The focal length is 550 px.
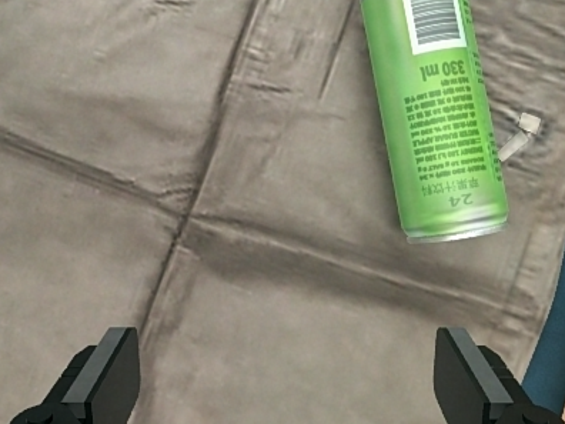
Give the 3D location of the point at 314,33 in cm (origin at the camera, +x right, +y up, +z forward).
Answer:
(2.0, 10.9, 33.1)

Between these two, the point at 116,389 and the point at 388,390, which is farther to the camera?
the point at 388,390

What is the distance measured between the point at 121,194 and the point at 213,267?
71 mm

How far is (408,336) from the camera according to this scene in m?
0.329

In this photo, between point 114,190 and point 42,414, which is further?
point 114,190

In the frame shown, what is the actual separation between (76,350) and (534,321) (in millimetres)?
274

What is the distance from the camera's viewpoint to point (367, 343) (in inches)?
13.00

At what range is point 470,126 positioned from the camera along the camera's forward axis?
0.273m

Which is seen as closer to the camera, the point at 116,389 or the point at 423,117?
the point at 116,389

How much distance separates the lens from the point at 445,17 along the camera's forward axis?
0.896 ft

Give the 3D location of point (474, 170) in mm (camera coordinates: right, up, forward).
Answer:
(96, 21, 273)

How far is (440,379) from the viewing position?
0.154 meters

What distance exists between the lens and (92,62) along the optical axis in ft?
1.102

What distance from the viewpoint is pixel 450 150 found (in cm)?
27.2

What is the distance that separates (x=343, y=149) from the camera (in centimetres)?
33.1

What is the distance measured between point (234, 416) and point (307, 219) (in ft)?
0.411
